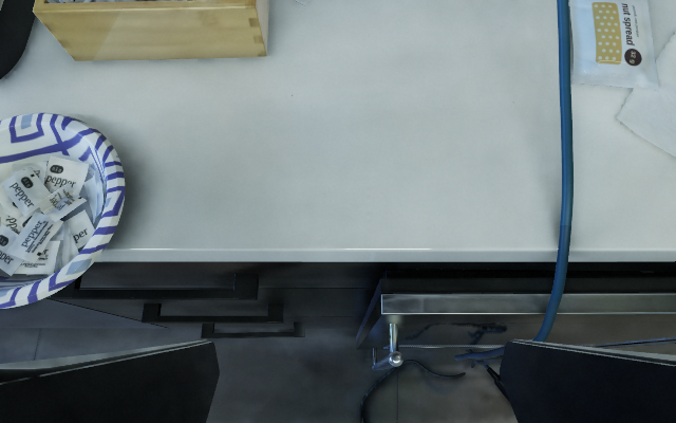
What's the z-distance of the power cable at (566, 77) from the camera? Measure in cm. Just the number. 34.1
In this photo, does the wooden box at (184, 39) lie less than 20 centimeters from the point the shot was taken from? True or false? False
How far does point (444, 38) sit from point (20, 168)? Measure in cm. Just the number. 38.2
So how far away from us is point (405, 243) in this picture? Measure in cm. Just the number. 35.2
